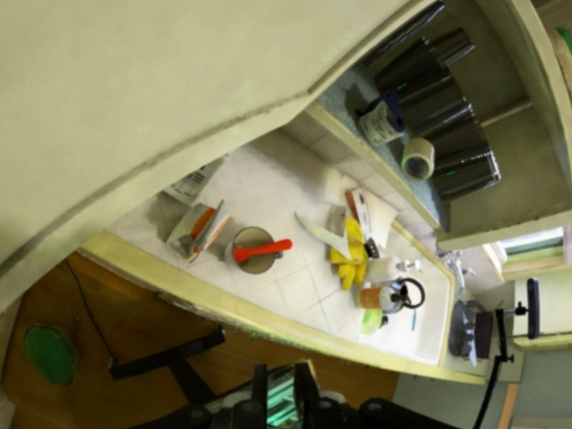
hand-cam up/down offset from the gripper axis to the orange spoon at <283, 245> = 49 mm up
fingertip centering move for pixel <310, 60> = 25 mm right; 209 mm up
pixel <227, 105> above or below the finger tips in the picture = above
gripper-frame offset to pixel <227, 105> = 35 mm left; 165 mm up; 37 mm forward
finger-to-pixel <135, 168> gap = 155 mm
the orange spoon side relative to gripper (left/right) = right
